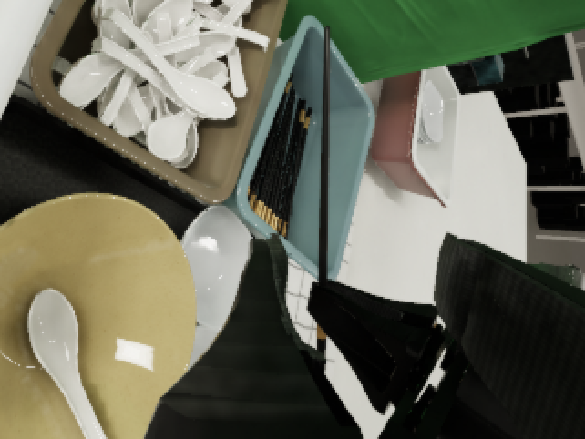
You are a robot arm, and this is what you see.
Am I right that the white spoon near x=62, y=348 is closer to the camera than the pink bin near x=400, y=121, or not?
yes
Am I right that the point at x=59, y=155 is closer to the camera than the point at x=252, y=28, or not?
yes
Am I right that the point at x=31, y=266 is closer to the camera than the point at x=348, y=90, or not?
yes
Am I right that the point at x=403, y=279 is closer to the camera than the point at x=133, y=336, or not?
no
Along the viewing direction, how far away is the point at x=472, y=71? Give it in centimeters. Digits only.
109.2
